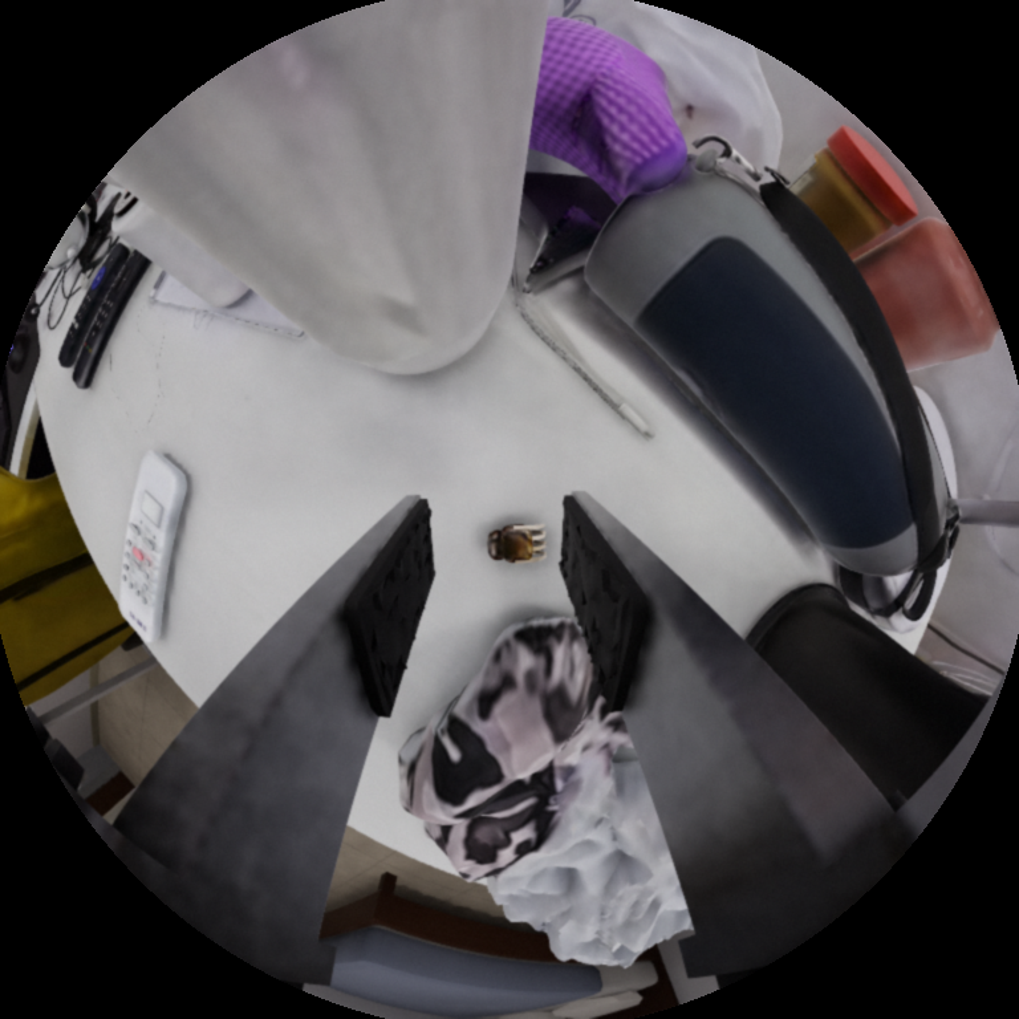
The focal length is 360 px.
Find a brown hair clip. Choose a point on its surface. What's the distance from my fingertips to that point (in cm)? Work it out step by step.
Where the fingertips would meet: pixel (496, 537), depth ≈ 9.4 cm
Brown hair clip: pixel (519, 542), depth ≈ 16.3 cm
Ahead = object depth − fingertip depth = 16.3 − 9.4 = 6.9 cm
Right of the fingertips ≈ 0.8 cm
Down from the fingertips ≈ 0.8 cm
Distance = √(ahead² + right² + down²) = √(6.9² + 0.8² + 0.8²) = 7.0 cm
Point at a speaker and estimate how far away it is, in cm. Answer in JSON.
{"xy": [711, 311], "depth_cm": 10.1}
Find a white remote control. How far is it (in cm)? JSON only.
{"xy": [159, 496], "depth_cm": 15.2}
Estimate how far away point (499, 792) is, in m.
0.127
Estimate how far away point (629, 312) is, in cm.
13.5
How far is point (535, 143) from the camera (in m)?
0.100
